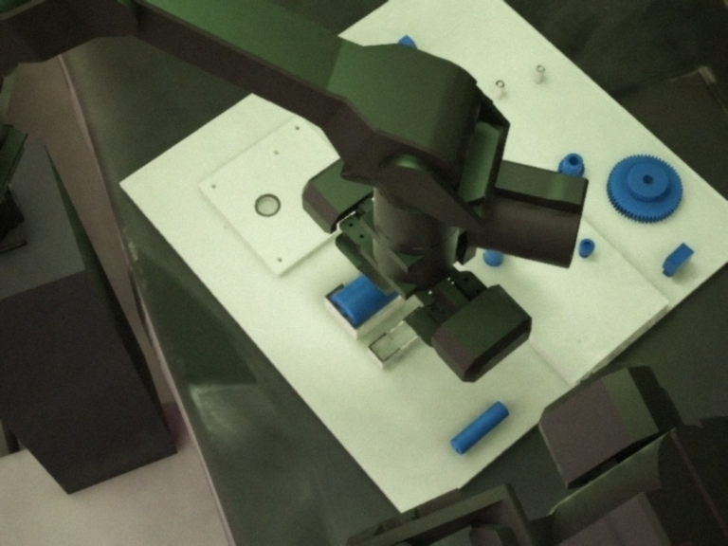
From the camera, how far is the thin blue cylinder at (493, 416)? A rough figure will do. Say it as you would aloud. eighty-eight centimetres
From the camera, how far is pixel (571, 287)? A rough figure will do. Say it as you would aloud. ninety-three centimetres
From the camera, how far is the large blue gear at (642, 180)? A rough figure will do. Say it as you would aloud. ninety-six centimetres
